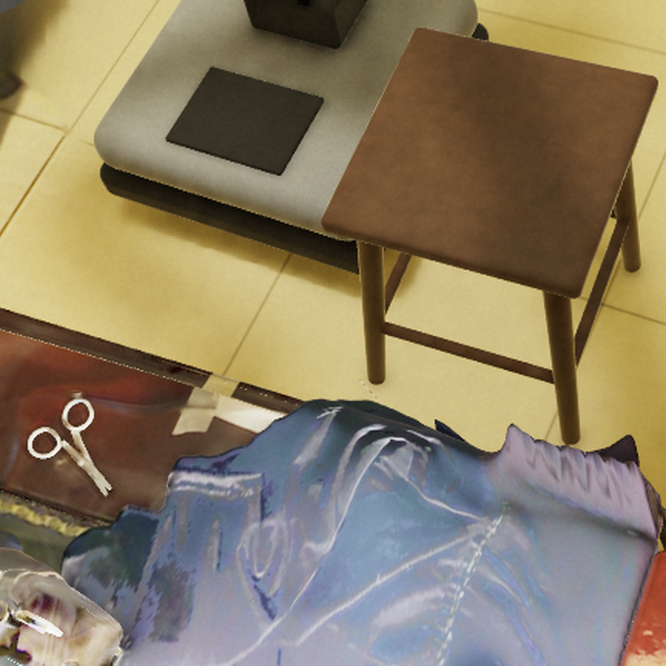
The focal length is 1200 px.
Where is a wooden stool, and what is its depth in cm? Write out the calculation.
Pixel: (484, 133)
Edges: (447, 352), (540, 52)
Size in the image = √((540 − 447)² + (352 − 52)²) = 314 px
Physical size ≈ 41.2 cm
Distance from the camera = focal length × physical size ÷ size in the image = 1200 × 41.2 ÷ 314 = 157.5 cm
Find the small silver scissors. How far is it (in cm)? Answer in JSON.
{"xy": [91, 470], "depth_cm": 91.2}
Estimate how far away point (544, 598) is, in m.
0.822
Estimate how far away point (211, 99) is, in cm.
181.8
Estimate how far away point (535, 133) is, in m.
1.430
